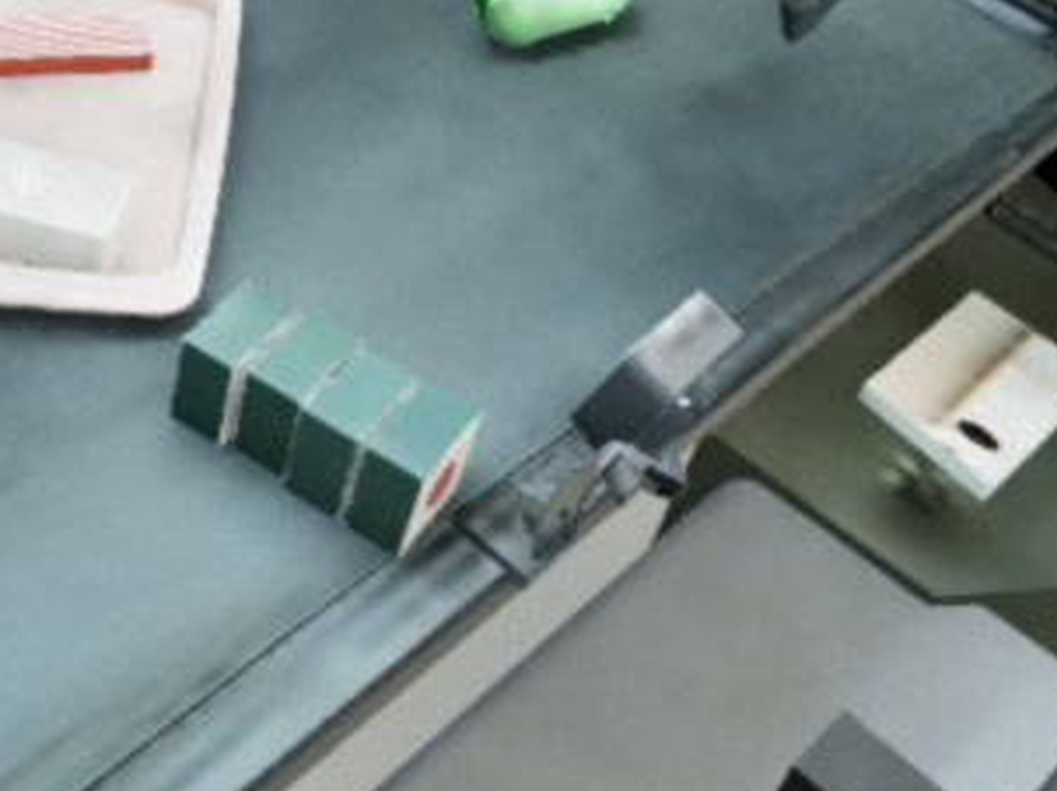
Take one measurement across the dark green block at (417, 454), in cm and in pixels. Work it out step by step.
Real size ≈ 5.2 cm
Edges: (367, 538), (453, 396)
Size in pixels = sqrt((453 - 367)^2 + (538 - 396)^2) = 166 px
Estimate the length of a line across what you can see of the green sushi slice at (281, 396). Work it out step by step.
Real size ≈ 5.1 cm
Edges: (247, 454), (328, 319)
Size in pixels = sqrt((328 - 247)^2 + (454 - 319)^2) = 157 px
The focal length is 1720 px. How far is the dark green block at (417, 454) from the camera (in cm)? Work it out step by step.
Distance = focal length * real size / size in pixels = 1720 * 5.2 / 166 = 53.9 cm
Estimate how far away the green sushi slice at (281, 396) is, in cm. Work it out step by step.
Distance = focal length * real size / size in pixels = 1720 * 5.1 / 157 = 55.9 cm
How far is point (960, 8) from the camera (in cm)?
87.3
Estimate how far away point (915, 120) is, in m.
0.79
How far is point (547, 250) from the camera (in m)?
0.67
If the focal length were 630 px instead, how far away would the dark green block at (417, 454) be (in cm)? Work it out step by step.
Distance = focal length * real size / size in pixels = 630 * 5.2 / 166 = 19.7 cm
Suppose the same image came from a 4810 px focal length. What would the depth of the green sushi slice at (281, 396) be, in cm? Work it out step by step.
Distance = focal length * real size / size in pixels = 4810 * 5.1 / 157 = 156.2 cm
